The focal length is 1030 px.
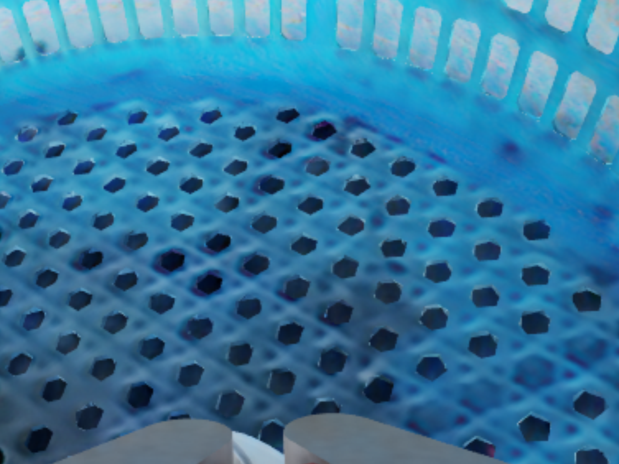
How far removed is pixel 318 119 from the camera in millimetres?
355

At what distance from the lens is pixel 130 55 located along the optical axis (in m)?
0.387

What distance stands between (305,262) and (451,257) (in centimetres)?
4.4

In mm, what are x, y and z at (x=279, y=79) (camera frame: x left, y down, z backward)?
(11, -55, -370)

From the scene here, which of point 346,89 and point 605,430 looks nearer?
point 605,430

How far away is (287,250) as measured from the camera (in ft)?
1.061

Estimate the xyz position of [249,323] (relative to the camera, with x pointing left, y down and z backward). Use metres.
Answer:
(0.018, 0.027, -0.309)

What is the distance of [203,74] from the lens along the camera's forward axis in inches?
14.87

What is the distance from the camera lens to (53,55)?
0.388m

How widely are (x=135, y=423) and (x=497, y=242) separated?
4.75 inches

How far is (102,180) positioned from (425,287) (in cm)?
12.0

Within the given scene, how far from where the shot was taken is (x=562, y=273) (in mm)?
307

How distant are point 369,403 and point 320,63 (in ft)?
0.443

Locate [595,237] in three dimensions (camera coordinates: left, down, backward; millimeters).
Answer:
(-85, 2, -313)

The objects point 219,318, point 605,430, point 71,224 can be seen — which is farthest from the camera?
point 71,224

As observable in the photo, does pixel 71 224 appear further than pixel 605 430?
Yes

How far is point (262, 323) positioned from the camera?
0.309 metres

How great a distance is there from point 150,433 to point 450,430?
10.8 centimetres

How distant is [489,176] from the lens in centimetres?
33.1

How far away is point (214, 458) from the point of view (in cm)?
19.1

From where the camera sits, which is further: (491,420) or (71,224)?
(71,224)

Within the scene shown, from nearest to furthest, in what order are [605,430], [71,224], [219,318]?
[605,430]
[219,318]
[71,224]

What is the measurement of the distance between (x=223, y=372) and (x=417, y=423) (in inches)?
2.27
